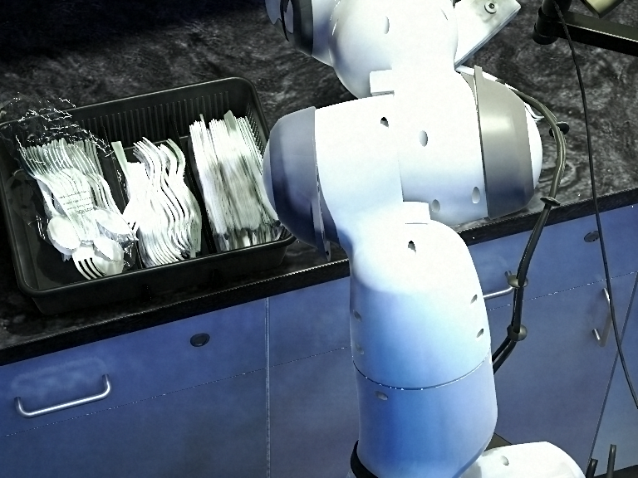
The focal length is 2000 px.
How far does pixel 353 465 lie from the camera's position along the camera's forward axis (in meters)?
1.624

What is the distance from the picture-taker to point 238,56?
2.394 m

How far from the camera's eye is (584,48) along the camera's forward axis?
7.906ft

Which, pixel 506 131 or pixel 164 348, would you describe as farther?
pixel 164 348

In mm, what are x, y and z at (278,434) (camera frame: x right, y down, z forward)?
(-51, 247, 2521)

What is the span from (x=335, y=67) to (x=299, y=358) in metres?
0.813

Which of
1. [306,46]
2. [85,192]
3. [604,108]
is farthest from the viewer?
[604,108]

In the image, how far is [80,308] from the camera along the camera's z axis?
2180 millimetres

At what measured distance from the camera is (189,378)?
2.345 meters

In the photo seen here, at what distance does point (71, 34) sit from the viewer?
7.907 feet

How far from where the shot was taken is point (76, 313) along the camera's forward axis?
218.2 centimetres

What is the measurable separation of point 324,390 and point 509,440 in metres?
0.380

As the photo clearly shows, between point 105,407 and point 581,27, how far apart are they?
2.445 feet

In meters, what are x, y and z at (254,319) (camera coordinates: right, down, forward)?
(-0.074, 0.093, 2.286)

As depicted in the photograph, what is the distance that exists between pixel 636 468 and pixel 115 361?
1.019 metres

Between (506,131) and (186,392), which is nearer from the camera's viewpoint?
(506,131)

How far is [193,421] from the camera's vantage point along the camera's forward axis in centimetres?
242.9

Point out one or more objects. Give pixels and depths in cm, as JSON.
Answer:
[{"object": "white forks", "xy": [151, 246], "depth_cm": 218.2}, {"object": "white plastic utensils", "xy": [54, 151], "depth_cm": 220.8}, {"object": "knife", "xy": [257, 176], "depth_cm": 223.3}]
